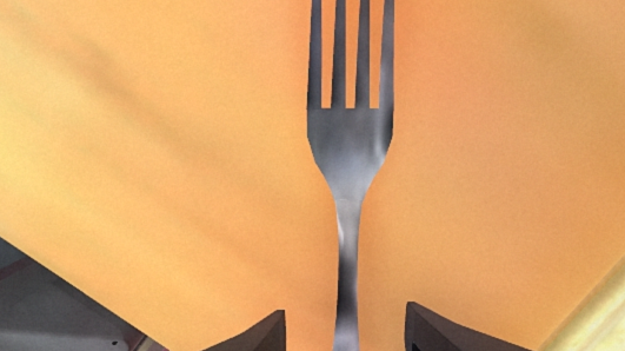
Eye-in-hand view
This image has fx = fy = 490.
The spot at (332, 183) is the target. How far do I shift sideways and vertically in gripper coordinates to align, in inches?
To center the spot at (332, 183) on the tool axis, the gripper moves 0.2 in to the left and 1.7 in up.
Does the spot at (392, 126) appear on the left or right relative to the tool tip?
Looks like right.
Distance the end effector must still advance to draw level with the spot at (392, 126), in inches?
The spot at (392, 126) is 0.6 in ahead.
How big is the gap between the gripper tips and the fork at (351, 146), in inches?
roughly 2.2 in
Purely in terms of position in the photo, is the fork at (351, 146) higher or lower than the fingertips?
The fork at (351, 146) is higher in the photo.
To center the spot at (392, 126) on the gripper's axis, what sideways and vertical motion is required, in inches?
To center the spot at (392, 126) on the tool axis, the gripper moves 0.6 in to the right and 2.4 in up.
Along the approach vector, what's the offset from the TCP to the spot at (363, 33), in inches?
Approx. 0.6 in.
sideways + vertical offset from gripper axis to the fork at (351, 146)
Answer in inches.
You'd move 0.1 in to the right and 2.1 in up.
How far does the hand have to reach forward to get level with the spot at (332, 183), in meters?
Around 0.011 m to go.
